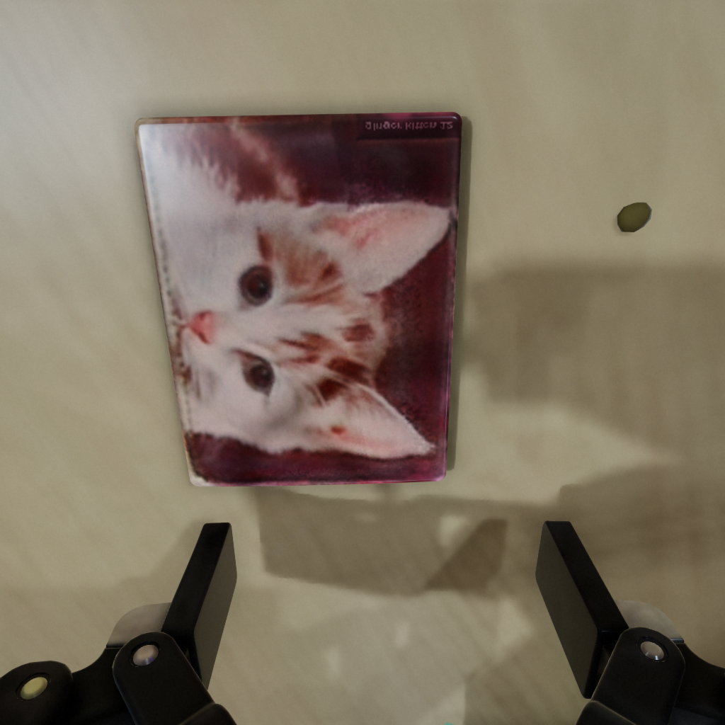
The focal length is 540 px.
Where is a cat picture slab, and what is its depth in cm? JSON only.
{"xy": [340, 229], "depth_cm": 13.0}
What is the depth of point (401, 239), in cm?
13.1
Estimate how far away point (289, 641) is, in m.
0.190
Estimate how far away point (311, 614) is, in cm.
18.5
